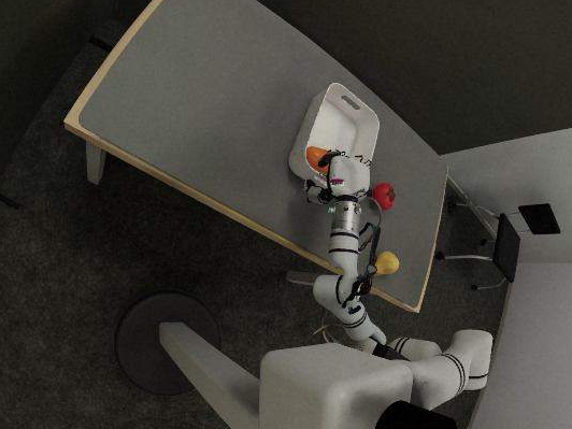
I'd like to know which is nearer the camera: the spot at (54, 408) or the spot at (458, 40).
Going with the spot at (458, 40).
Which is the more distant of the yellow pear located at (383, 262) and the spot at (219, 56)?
The yellow pear located at (383, 262), it's more distant.
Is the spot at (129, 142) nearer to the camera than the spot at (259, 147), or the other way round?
The spot at (129, 142), I think.
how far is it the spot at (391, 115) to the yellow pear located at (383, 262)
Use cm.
52.0 cm
